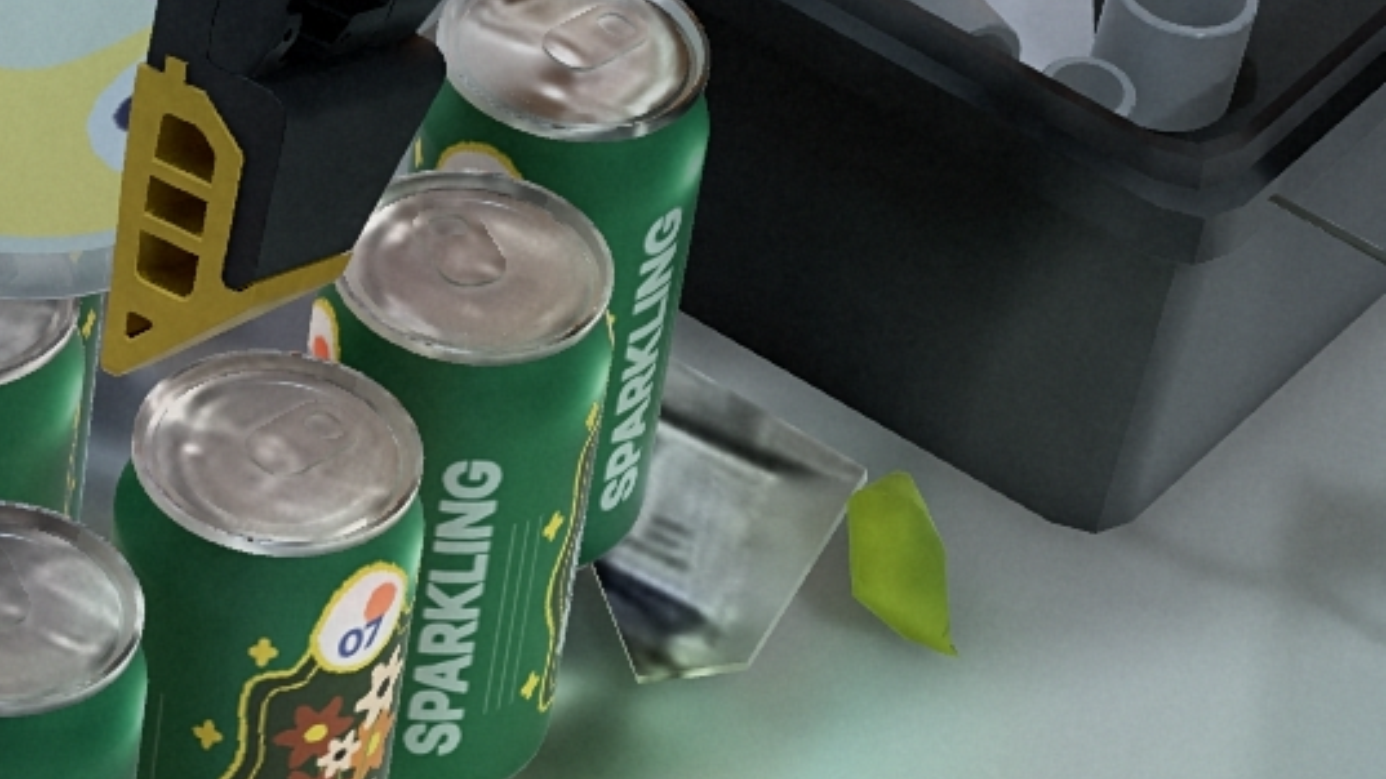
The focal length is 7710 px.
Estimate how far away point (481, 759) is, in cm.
148.5
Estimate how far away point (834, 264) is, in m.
1.57
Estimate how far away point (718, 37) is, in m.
1.55
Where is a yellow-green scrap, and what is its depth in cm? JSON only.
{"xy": [907, 584], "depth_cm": 153.3}
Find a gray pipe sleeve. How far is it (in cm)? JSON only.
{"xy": [1196, 29], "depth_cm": 155.3}
